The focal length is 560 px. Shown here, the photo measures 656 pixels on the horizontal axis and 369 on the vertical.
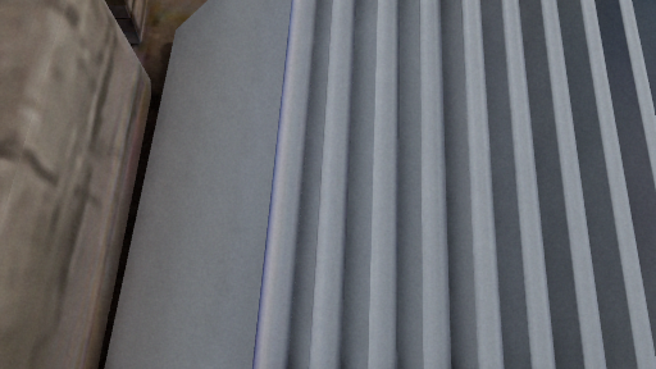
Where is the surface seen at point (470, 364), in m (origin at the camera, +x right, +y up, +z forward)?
(0.046, -0.058, 0.178)

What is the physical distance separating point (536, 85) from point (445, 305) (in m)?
0.10

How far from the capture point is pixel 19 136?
0.668 ft

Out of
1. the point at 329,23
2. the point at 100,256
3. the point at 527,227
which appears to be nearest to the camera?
the point at 527,227

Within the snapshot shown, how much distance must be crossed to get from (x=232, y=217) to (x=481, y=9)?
142 millimetres

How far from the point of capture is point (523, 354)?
0.18m

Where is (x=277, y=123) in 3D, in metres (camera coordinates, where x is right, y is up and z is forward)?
(-0.019, 0.023, 0.209)

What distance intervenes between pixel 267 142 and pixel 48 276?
103 millimetres

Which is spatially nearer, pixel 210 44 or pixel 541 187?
pixel 541 187

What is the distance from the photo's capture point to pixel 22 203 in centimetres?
20.2

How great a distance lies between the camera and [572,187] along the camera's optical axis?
0.21 meters

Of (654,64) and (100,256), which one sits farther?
(100,256)

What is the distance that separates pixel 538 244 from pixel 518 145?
0.125ft

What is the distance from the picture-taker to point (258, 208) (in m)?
0.20

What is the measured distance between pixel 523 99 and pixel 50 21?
7.62 inches

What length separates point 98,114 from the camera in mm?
260

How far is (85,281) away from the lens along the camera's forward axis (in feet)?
0.82

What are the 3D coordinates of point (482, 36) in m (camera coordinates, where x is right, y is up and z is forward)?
(0.067, 0.064, 0.239)

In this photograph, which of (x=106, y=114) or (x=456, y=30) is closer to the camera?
(x=456, y=30)

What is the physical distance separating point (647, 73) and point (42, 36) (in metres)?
0.25

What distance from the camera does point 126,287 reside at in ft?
0.87

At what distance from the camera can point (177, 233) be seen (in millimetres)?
242

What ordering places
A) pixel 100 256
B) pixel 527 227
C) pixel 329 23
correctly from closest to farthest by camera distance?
pixel 527 227
pixel 329 23
pixel 100 256
